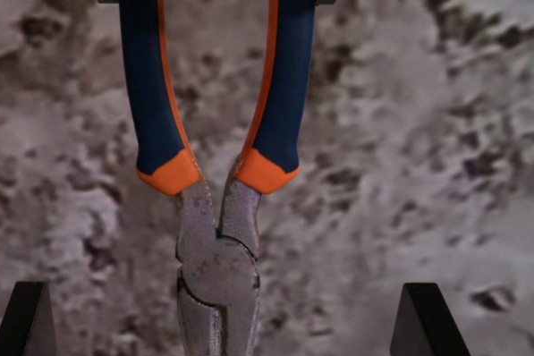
> Checking alignment with the spot at (391, 205): does the arm go left or right? Answer in JSON.
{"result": "right"}
> Figure out the distance from the fingertips to the spot at (513, 351). Measure in inches. Answer in JSON.
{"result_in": 10.7}
> need to line the fingers up with the spot at (489, 82), which way, left or right? Answer in JSON.
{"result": "right"}
> Robot, how far forward along the approach axis is the spot at (391, 205) from your fingertips? Measure in inches. Answer in JSON.
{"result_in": 6.8}
